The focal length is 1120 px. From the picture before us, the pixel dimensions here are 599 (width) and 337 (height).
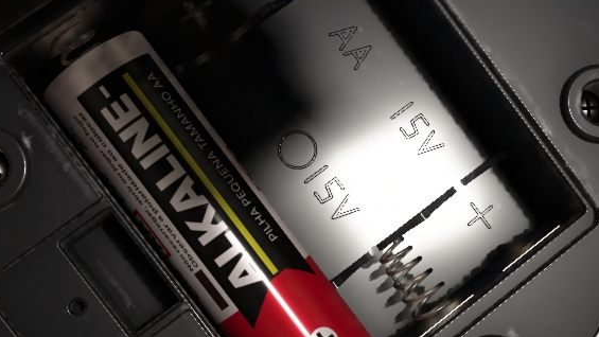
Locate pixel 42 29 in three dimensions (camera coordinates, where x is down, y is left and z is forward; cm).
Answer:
(-1.6, 2.9, 13.1)

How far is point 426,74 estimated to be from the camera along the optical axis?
150mm

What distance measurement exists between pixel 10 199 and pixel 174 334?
0.075 ft

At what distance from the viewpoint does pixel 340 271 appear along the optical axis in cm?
14.6

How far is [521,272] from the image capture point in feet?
0.44

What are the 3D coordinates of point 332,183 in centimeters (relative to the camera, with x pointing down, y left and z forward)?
(0.2, -0.4, 14.7)

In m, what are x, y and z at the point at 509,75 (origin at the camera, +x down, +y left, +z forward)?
(-0.011, -0.025, 0.133)

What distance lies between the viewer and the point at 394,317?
0.479 ft

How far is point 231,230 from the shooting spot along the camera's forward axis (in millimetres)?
132

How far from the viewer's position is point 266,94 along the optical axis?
147 millimetres

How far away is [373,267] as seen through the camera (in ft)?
0.48

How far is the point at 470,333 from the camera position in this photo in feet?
0.43

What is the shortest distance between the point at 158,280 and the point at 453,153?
4.2 centimetres

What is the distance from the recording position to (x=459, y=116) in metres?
0.15
